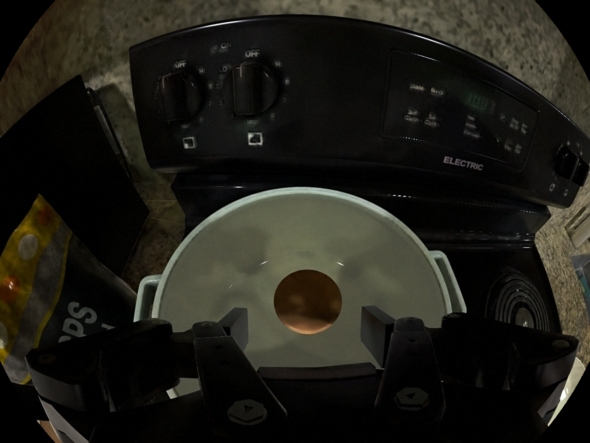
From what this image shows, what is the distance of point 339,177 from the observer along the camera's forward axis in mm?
291

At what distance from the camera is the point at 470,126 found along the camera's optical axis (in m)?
0.175

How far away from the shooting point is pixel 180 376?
0.062 m

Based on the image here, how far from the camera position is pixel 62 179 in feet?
0.628

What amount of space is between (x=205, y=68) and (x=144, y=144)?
0.117m

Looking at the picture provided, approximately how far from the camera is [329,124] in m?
0.195

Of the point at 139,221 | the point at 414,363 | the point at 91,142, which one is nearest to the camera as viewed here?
the point at 414,363

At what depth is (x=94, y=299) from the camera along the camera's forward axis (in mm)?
182

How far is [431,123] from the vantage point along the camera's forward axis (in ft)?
0.597

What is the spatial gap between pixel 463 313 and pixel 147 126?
30.3 cm

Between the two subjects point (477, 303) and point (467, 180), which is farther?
point (477, 303)

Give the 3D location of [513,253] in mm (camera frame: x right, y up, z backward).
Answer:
(459, -66, -309)

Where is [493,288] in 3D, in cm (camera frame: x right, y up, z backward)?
(34.9, -11.7, -27.4)

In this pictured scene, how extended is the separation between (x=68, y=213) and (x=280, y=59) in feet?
1.139

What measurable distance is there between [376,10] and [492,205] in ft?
1.106

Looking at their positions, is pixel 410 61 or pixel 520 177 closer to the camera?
pixel 410 61

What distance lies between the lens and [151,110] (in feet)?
0.612
